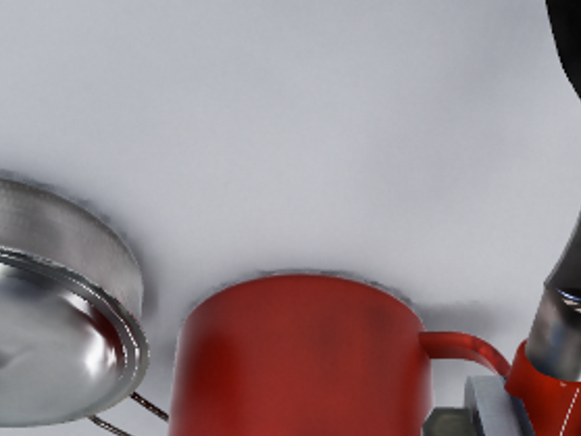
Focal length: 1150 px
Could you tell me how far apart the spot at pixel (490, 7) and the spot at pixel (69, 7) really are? 94 mm
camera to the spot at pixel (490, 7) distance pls 257 mm
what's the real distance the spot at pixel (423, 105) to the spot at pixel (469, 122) 13 mm
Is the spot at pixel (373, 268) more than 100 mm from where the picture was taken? yes
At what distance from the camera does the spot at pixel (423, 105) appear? 282 mm
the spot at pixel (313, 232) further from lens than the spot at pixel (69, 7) yes
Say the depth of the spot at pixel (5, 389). 325 mm
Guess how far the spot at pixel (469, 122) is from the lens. 287 mm
